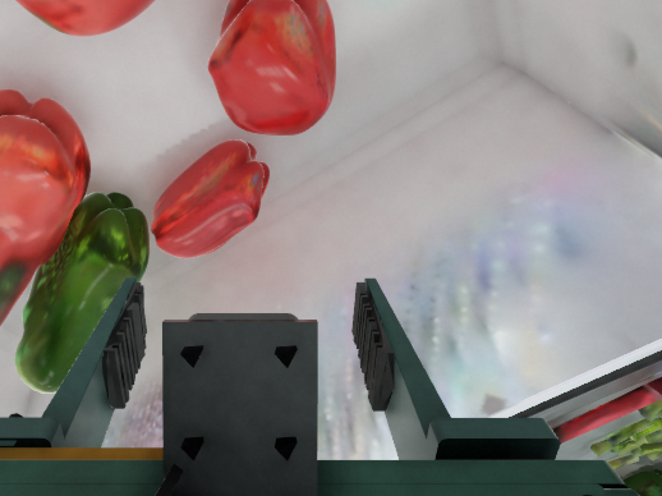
Q1. Does the end effector have to travel left to line up with point x=658, y=196?
(a) No
(b) Yes
A1. (a)

Q2. Looking at the image, how far left or right of the fingertips is point x=173, y=100?
(a) 2.2 in to the right
(b) 2.2 in to the left
A2. (b)

Q3. which way in the cam pic up or down so the jaws face the red bell pepper seen at x=261, y=78
(a) up
(b) down
A3. (a)

Q4. How far from the camera would you say the red bell pepper seen at x=261, y=78 is?
(a) 10.3 in
(b) 5.8 in
A4. (a)

